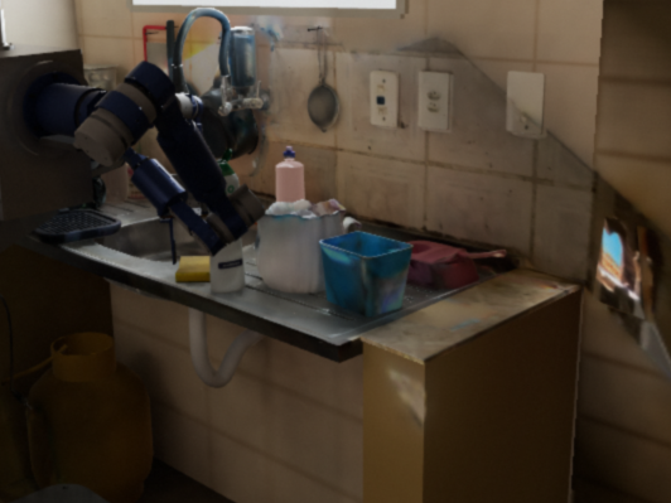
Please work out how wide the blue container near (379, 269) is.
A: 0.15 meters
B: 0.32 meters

A

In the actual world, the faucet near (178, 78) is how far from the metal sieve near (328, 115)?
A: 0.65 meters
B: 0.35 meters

B

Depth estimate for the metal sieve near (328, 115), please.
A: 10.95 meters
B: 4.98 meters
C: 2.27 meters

C

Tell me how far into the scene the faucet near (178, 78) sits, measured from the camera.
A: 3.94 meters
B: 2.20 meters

B

